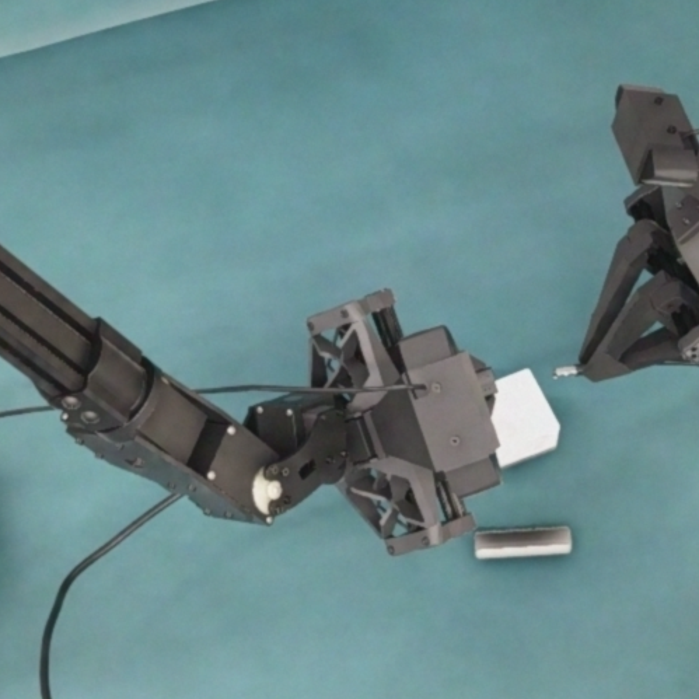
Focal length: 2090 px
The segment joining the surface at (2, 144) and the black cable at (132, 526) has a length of 0.4 meters.
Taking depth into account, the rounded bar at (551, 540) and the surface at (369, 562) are 0.1 meters apart.
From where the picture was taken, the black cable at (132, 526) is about 1.3 meters away.
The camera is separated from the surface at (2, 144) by 1.5 meters.
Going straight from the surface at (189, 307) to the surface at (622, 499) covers 0.3 meters.
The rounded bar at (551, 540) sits 1.3 meters from the camera.
